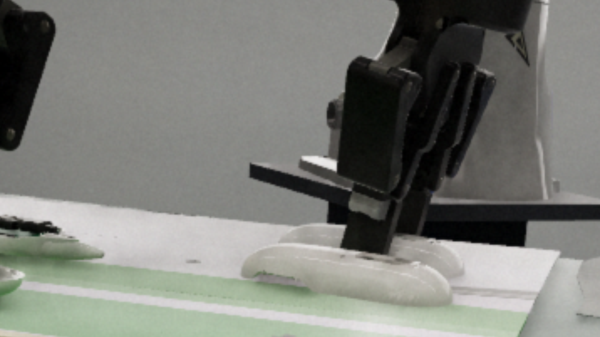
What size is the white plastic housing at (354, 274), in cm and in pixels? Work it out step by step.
Actual size ≈ 9.4 cm
Opposite edges: (246, 258), (450, 289)
Size in pixels = sqrt((450 - 246)^2 + (289 - 258)^2) = 206 px
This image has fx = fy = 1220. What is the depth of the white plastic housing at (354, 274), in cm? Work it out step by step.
Depth = focal length * actual size / size in pixels = 1220 * 9.4 / 206 = 55.7 cm
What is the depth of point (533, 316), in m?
0.535
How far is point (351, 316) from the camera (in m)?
0.481
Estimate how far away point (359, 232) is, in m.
0.582
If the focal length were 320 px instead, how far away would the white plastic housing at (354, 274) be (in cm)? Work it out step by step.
Depth = focal length * actual size / size in pixels = 320 * 9.4 / 206 = 14.6 cm
